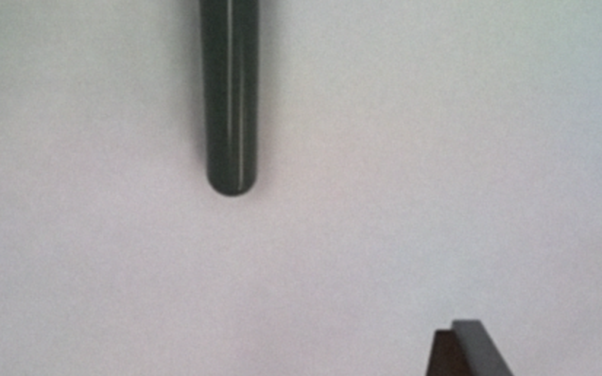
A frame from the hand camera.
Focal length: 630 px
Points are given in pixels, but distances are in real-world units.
The spot at pixel (x=270, y=8) and the spot at pixel (x=583, y=50) sit about 9.5 cm from each other.
Of the spot at pixel (x=215, y=66) and the spot at pixel (x=531, y=95), the camera is closer to the spot at pixel (x=215, y=66).
From where the picture was taken, the spot at pixel (x=583, y=50) is about 20.0 cm away.
The spot at pixel (x=270, y=8) lies at roughly 18.4 cm from the camera.
Relative to the camera, the spot at pixel (x=516, y=328) sits at a depth of 28.4 cm.
Measured from the camera, the spot at pixel (x=47, y=295) is 25.3 cm away.
